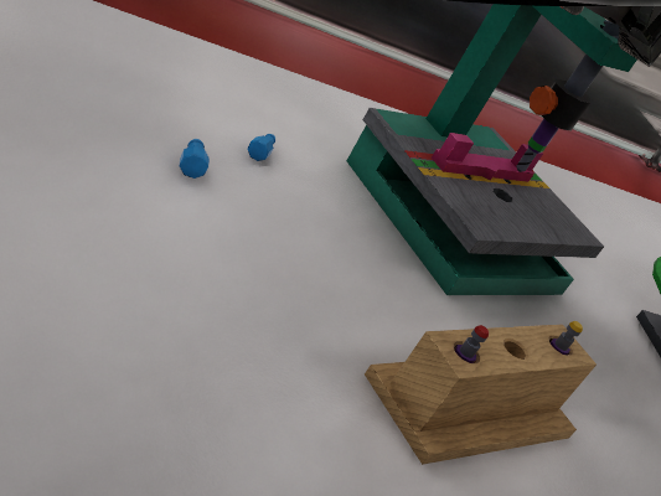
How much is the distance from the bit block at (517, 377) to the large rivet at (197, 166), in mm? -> ~290 millimetres
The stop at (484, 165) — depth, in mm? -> Its depth is about 808 millimetres.
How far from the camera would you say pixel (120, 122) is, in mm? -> It's 732 millimetres away.
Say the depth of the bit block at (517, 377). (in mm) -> The depth is 597 millimetres.
